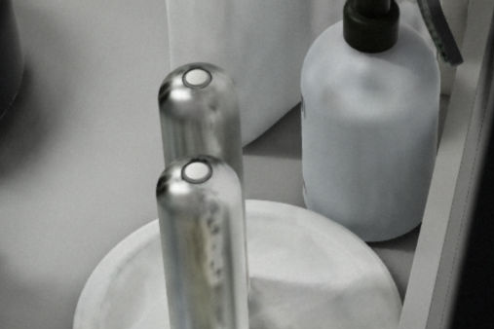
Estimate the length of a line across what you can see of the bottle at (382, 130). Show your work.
Physical size ≈ 9.5 cm
Edges: (302, 130), (437, 130)
Size in the image = 437 − 302 = 135 px
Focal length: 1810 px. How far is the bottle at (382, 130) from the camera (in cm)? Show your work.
Distance = focal length × physical size / size in the image = 1810 × 9.5 / 135 = 127.4 cm
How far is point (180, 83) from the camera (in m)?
1.13
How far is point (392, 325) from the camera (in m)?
1.25
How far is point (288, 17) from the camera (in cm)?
134.6
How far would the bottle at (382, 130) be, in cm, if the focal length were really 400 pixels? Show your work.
Distance = focal length × physical size / size in the image = 400 × 9.5 / 135 = 28.1 cm
